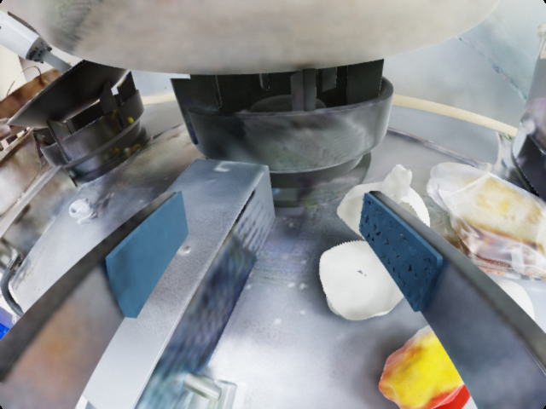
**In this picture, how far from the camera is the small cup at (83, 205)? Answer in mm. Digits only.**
300

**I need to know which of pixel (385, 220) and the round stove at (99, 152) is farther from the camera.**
round stove at (99, 152)

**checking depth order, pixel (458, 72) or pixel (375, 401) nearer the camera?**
pixel (375, 401)

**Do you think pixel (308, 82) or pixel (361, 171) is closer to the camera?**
pixel (308, 82)

